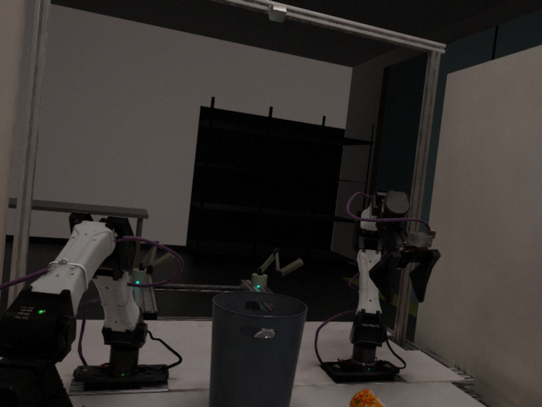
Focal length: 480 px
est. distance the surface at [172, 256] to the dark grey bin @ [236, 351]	914 millimeters.
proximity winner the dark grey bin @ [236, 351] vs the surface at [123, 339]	The dark grey bin @ [236, 351].
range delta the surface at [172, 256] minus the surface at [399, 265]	634 millimeters.
